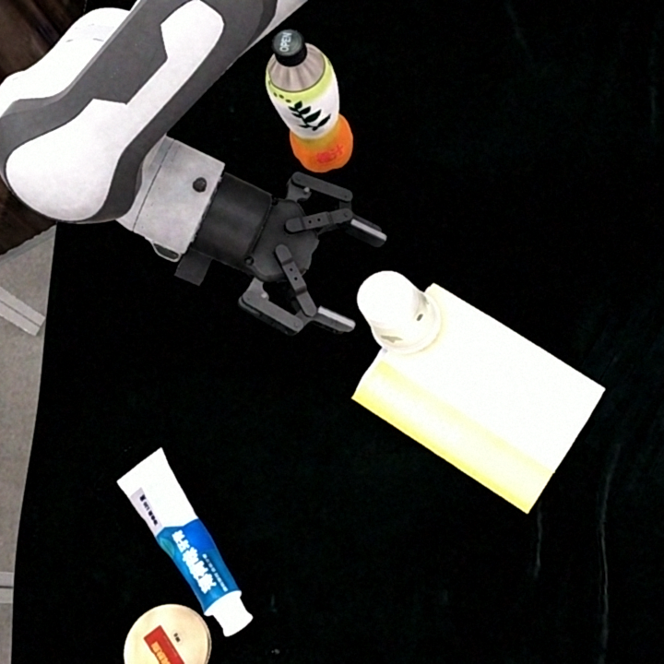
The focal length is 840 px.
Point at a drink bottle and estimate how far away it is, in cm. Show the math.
Position in the image: (315, 93)
Edges: (283, 119), (339, 100)
Span in pixels = √((339 − 283)² + (119 − 100)²) = 59 px
Physical span ≈ 5.9 cm
Depth = focal length × physical span ÷ span in pixels = 840 × 5.9 ÷ 59 = 84.0 cm
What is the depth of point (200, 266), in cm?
78.4
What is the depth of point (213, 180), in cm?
70.7
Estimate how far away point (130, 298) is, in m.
0.894
